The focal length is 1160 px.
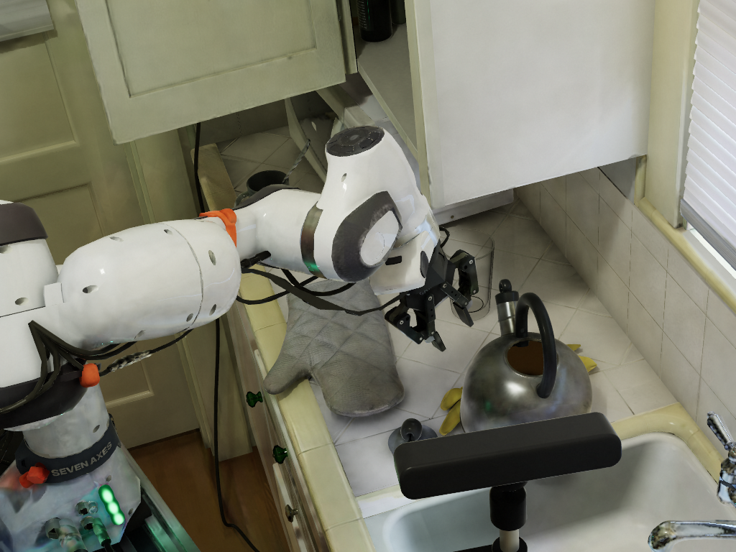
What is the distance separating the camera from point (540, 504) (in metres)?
1.716

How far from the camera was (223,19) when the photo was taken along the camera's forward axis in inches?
70.47

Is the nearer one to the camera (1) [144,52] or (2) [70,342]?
(2) [70,342]

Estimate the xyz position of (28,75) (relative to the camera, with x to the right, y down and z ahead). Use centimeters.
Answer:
(-70.5, -41.7, 240.9)

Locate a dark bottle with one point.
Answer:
(380, 19)

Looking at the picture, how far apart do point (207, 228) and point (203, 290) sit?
70 mm

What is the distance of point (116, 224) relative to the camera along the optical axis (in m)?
2.655

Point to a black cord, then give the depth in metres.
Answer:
(215, 438), 2.745 metres

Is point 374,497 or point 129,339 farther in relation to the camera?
point 374,497

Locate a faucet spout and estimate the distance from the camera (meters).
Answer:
(725, 529), 1.300 meters

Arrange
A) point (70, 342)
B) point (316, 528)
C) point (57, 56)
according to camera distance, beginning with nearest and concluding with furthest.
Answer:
point (70, 342) → point (316, 528) → point (57, 56)

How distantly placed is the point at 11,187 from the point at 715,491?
1.626 m

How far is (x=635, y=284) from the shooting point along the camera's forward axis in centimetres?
178.1

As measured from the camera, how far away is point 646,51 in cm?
155.1

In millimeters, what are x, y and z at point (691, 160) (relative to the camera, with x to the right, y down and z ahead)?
(427, -152, 1531)

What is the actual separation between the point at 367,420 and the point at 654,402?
43.2 centimetres

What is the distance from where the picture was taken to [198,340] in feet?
9.051

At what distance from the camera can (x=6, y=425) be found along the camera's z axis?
3.475 ft

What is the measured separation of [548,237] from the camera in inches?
82.70

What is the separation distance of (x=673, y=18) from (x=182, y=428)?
194.8 centimetres
